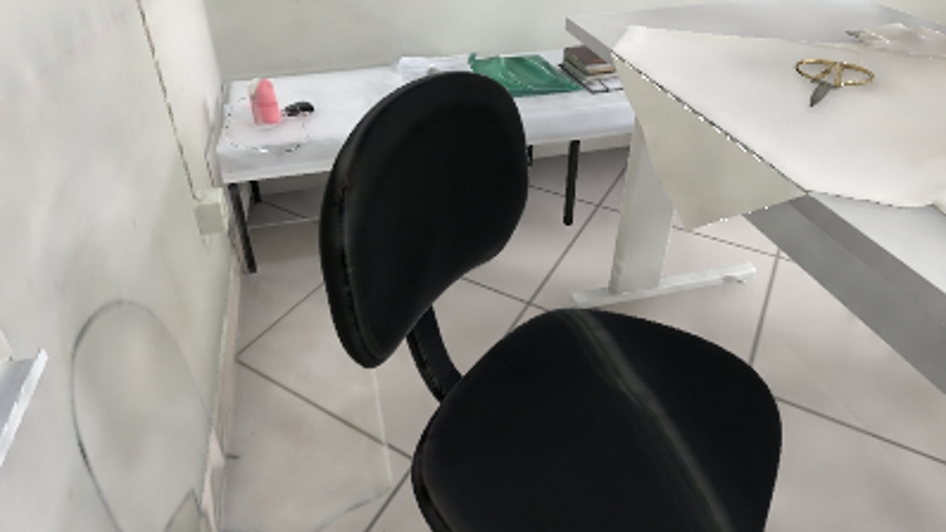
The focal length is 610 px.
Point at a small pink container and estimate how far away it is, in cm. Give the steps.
Pixel: (269, 110)
Endpoints: (258, 78), (269, 125)
Apparent size = √((269 − 258)² + (125 − 78)²) = 48 px
True size ≈ 11.7 cm
Depth = focal length × true size / apparent size = 610 × 11.7 / 48 = 148.7 cm
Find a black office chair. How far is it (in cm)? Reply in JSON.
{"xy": [571, 407], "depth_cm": 72.1}
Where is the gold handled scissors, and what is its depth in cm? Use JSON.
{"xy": [818, 96], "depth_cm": 81.2}
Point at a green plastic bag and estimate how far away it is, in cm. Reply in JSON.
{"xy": [538, 81], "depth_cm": 171.0}
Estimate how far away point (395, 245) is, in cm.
63.3
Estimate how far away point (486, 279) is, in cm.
163.5
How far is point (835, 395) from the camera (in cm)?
128.8
